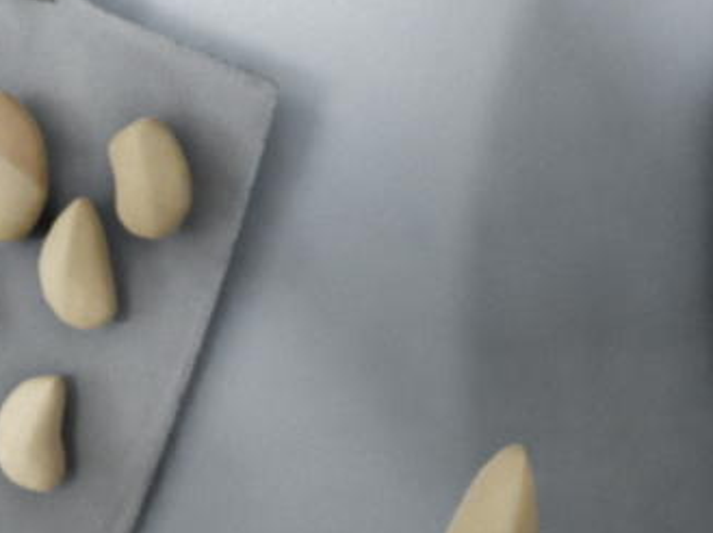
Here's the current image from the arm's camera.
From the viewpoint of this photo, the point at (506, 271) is 25.2 centimeters away.
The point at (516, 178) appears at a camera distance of 24.7 centimeters.
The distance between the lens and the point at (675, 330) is 24.9 centimeters.
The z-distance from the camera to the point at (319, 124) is 25.1 centimeters.
